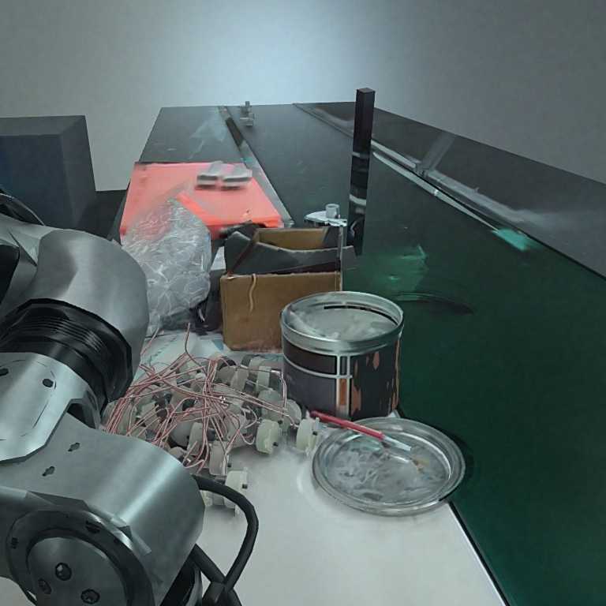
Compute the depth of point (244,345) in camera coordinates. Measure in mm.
790 mm

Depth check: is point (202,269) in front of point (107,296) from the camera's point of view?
nope

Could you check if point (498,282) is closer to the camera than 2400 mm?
yep

